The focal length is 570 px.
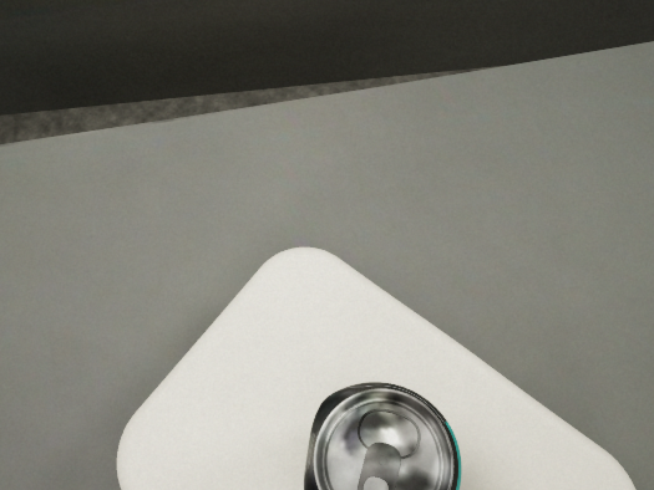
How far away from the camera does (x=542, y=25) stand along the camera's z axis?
4.606 ft

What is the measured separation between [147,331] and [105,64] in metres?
1.126

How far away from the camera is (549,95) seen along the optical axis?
1.772 feet

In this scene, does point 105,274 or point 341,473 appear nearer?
point 341,473

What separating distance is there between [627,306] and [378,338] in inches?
8.97

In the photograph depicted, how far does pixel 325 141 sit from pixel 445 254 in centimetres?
15.2

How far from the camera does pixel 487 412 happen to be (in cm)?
33.7

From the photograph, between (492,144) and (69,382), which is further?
(492,144)

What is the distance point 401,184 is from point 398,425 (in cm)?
30.7

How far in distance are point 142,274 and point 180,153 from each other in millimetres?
121

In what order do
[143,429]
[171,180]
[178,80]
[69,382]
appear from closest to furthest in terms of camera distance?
[143,429] → [69,382] → [171,180] → [178,80]

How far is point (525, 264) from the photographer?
472mm

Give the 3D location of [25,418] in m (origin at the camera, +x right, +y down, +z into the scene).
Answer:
(-0.229, 0.132, 0.435)

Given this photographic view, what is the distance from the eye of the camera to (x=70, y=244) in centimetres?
49.5

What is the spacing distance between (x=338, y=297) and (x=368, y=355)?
4.1 centimetres

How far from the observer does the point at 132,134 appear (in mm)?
539

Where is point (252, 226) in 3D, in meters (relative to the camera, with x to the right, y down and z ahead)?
(-0.065, -0.016, 0.495)

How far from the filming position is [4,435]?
0.431 metres

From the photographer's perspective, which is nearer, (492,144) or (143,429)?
(143,429)

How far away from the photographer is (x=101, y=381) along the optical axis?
0.445 metres

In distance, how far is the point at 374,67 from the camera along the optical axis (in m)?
1.486

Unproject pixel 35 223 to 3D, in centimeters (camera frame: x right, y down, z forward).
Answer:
(-25.7, -1.9, 50.4)

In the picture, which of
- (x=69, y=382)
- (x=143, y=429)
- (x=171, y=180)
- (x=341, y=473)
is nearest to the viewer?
(x=341, y=473)
